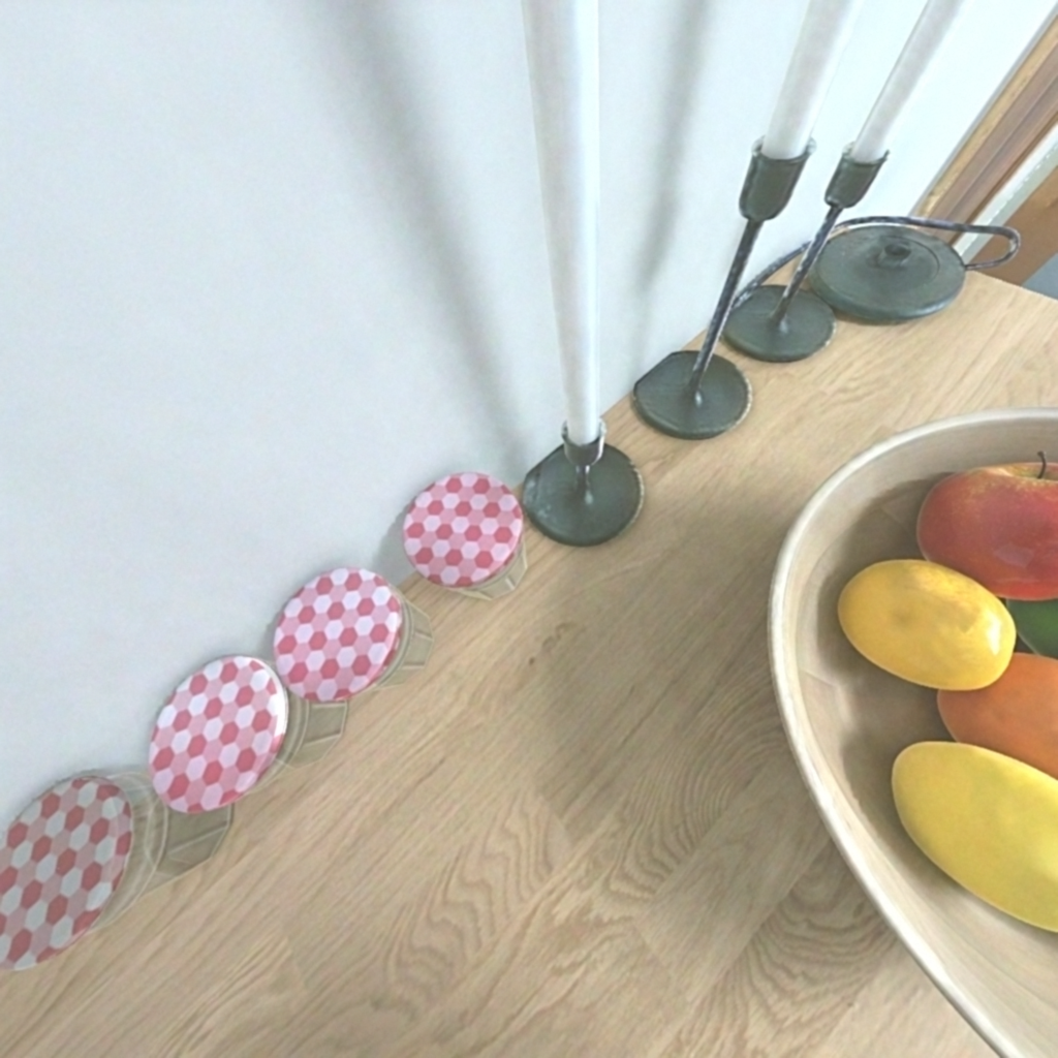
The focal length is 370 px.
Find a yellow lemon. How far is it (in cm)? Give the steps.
Location: (946, 815)
Edges: (958, 882), (1018, 761)
Size in pixels = sqrt((1018 - 958)**2 + (882 - 761)**2) = 135 px
Actual size ~ 6.5 cm
Distance = focal length * actual size / size in pixels = 370 * 6.5 / 135 = 17.8 cm
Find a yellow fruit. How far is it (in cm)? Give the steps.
Location: (946, 619)
Edges: (904, 678), (948, 568)
Size in pixels = sqrt((948 - 904)**2 + (678 - 568)**2) = 118 px
Actual size ~ 6.9 cm
Distance = focal length * actual size / size in pixels = 370 * 6.9 / 118 = 21.6 cm
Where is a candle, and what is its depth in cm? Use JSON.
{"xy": [551, 38], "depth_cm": 10.4}
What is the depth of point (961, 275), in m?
0.383
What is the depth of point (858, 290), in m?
0.393
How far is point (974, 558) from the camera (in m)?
0.207
